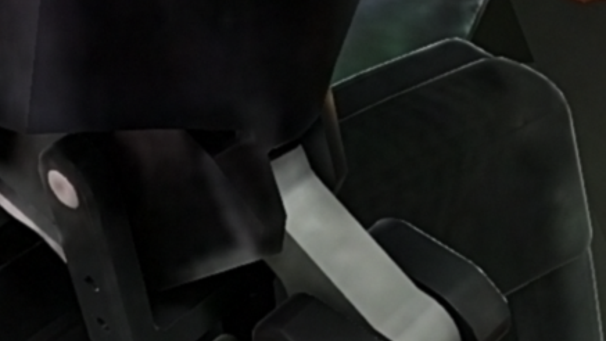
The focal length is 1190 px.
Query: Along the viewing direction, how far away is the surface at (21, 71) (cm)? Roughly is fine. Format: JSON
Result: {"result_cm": 12}
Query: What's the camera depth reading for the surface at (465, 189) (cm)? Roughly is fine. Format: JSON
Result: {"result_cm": 27}
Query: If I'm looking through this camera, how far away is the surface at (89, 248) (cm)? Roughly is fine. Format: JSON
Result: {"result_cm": 17}
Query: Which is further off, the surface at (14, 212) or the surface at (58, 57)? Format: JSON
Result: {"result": "surface at (14, 212)"}
